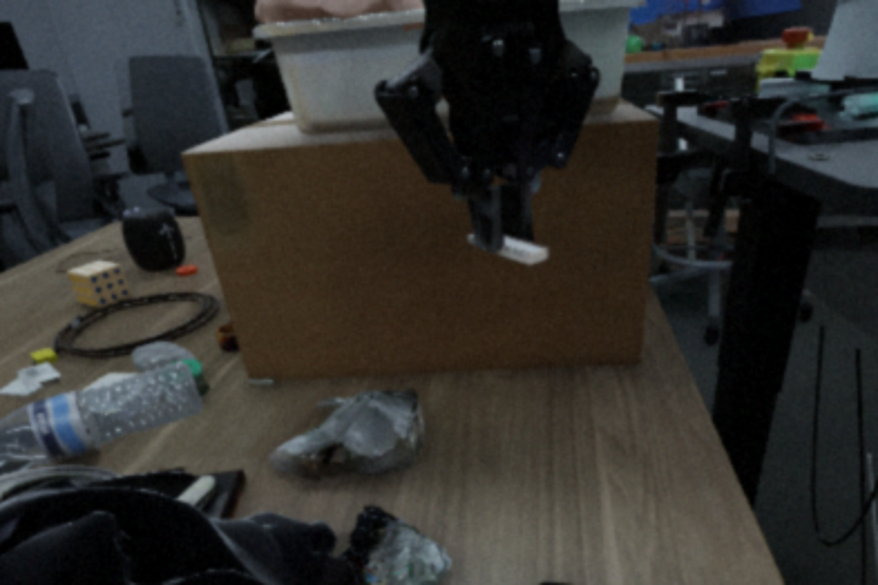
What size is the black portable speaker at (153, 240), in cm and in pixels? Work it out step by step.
True span ≈ 10.7 cm
Edge pixels: (143, 210), (163, 270)
Span in pixels = √((163 - 143)² + (270 - 210)²) = 63 px
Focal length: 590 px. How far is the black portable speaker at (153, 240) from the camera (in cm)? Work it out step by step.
Distance = focal length · true span / span in pixels = 590 · 10.7 / 63 = 100.2 cm
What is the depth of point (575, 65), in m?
0.32
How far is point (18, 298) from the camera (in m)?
1.01
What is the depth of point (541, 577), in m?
0.42
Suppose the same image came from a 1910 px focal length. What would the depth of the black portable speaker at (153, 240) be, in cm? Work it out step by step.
Distance = focal length · true span / span in pixels = 1910 · 10.7 / 63 = 324.4 cm
